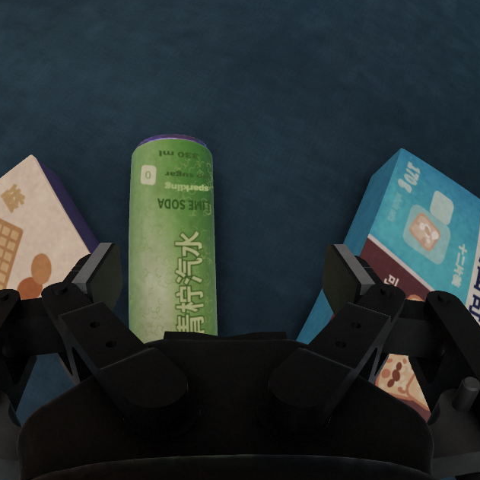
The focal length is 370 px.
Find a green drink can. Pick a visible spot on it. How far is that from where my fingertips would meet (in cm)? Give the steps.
Where the fingertips would meet: at (222, 259), depth ≈ 15.6 cm
Green drink can: at (160, 289), depth ≈ 20.8 cm
Ahead = object depth - fingertip depth = 20.8 - 15.6 = 5.2 cm
Right of the fingertips ≈ -3.6 cm
Down from the fingertips ≈ 2.2 cm
Straight-line distance = √(ahead² + right² + down²) = √(5.2² + (-3.6)² + 2.2²) = 6.7 cm
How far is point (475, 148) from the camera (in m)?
0.287
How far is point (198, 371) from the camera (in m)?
0.077
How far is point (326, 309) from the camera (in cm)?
21.9
